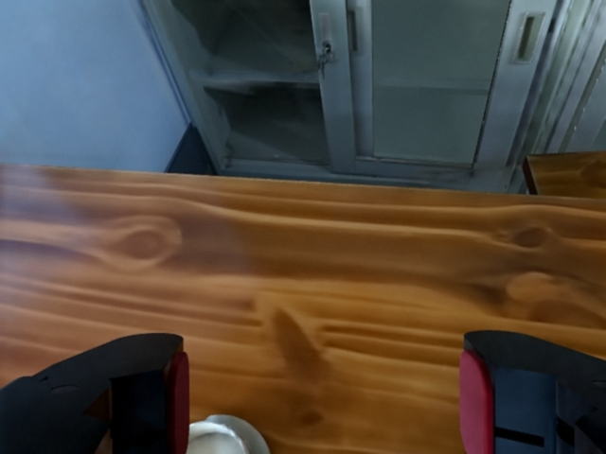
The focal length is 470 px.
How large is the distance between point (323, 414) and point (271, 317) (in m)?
0.071

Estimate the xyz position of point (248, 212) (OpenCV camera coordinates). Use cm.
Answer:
(-4.2, -1.1, 36.8)

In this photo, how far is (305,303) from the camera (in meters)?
0.316

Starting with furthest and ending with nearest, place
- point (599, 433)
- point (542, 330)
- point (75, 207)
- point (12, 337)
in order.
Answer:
point (75, 207)
point (12, 337)
point (542, 330)
point (599, 433)

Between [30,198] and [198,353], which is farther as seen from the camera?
[30,198]

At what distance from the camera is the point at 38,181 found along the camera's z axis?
0.418m

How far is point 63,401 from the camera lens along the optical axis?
0.107 m

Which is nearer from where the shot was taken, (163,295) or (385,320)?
(385,320)

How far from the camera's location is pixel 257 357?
0.980 ft

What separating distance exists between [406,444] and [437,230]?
0.145 meters

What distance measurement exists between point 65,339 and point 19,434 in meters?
0.259

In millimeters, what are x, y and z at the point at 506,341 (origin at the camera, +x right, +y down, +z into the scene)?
(70, 39, 163)

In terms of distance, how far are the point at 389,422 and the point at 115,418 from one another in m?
0.180

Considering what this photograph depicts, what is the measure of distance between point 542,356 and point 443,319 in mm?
154

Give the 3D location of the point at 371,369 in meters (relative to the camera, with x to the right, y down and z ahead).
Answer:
(0.041, 0.086, 0.285)

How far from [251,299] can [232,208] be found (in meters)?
0.083

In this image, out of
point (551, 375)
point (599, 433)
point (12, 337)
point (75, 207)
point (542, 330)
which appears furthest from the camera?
point (75, 207)

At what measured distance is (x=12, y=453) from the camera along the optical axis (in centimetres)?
8.3

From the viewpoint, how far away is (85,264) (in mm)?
358

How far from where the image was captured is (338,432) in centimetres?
26.7

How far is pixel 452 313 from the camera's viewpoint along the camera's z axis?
0.299 metres

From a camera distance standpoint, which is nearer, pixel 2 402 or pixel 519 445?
pixel 2 402

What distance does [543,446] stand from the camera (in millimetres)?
130
